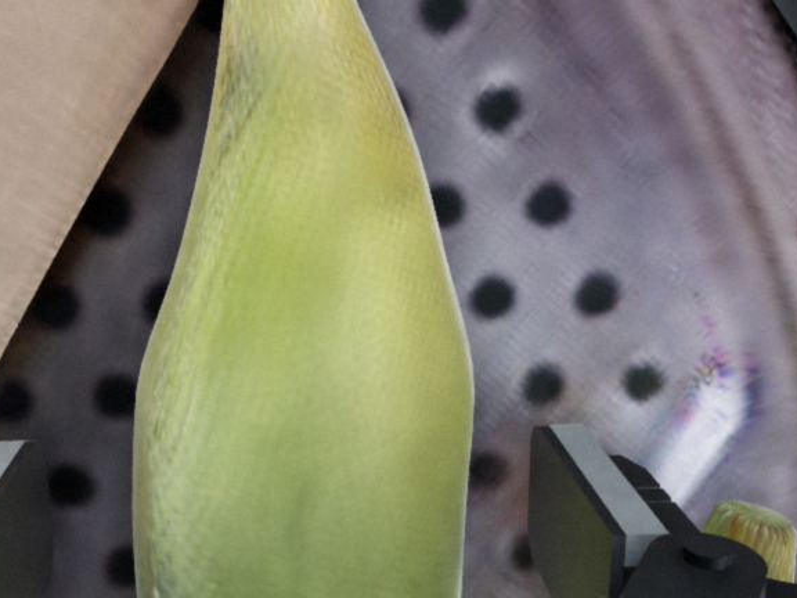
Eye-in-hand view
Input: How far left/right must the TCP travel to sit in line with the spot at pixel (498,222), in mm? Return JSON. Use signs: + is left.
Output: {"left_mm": -33}
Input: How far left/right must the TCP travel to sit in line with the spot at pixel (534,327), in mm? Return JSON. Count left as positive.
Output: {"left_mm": -39}
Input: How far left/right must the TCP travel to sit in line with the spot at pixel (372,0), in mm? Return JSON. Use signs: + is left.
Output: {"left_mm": -13}
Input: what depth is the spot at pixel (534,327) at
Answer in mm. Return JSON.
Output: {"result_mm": 156}
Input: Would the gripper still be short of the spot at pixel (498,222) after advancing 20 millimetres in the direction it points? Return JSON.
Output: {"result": false}
